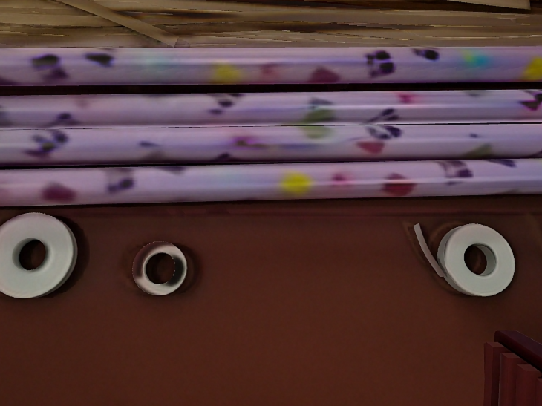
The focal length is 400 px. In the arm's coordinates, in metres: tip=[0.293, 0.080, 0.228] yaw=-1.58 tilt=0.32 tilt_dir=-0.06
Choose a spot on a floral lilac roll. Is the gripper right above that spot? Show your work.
Floral lilac roll: pixel (215, 180)
Spot straight below the gripper: (237, 319)
Error right in the picture ≈ -0.017 m
Error up in the picture ≈ 0.104 m
Picture right, in the arm's axes = (cos(yaw), sin(yaw)) = (cos(-1.58), sin(-1.58)) = (-0.009, -1.000)
Picture up, in the arm's axes = (-sin(yaw), cos(yaw)) = (1.000, -0.009)
Move = error right × picture right + error up × picture up = -0.017 × (-0.009, -1.000) + 0.104 × (1.000, -0.009) = (0.104, 0.016) m
Target = tip + move = (0.293, 0.080) + (0.104, 0.016) = (0.397, 0.096) m
Distance to move = √(0.104² + 0.016²) = 0.105 m
Lined up (within 0.02 m)? 0.105 ≥ 0.02, so no
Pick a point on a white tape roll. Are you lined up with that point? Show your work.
White tape roll: pixel (462, 235)
Spot straight below the gripper: (237, 319)
Error right in the picture ≈ 0.177 m
Error up in the picture ≈ 0.065 m
Picture right, in the arm's axes = (cos(yaw), sin(yaw)) = (cos(-1.58), sin(-1.58)) = (-0.009, -1.000)
Picture up, in the arm's axes = (-sin(yaw), cos(yaw)) = (1.000, -0.009)
Move = error right × picture right + error up × picture up = 0.177 × (-0.009, -1.000) + 0.065 × (1.000, -0.009) = (0.063, -0.178) m
Target = tip + move = (0.293, 0.080) + (0.063, -0.178) = (0.356, -0.098) m
Distance to move = √(0.063² + (-0.178)²) = 0.189 m
Lined up (within 0.02 m)? 0.189 ≥ 0.02, so no
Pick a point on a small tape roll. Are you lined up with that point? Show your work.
Small tape roll: pixel (151, 247)
Spot straight below the gripper: (237, 319)
Error right in the picture ≈ -0.068 m
Error up in the picture ≈ 0.054 m
Picture right, in the arm's axes = (cos(yaw), sin(yaw)) = (cos(-1.58), sin(-1.58)) = (-0.009, -1.000)
Picture up, in the arm's axes = (-sin(yaw), cos(yaw)) = (1.000, -0.009)
Move = error right × picture right + error up × picture up = -0.068 × (-0.009, -1.000) + 0.054 × (1.000, -0.009) = (0.055, 0.068) m
Target = tip + move = (0.293, 0.080) + (0.055, 0.068) = (0.348, 0.148) m
Distance to move = √(0.055² + 0.068²) = 0.087 m
Lined up (within 0.02 m)? 0.087 ≥ 0.02, so no
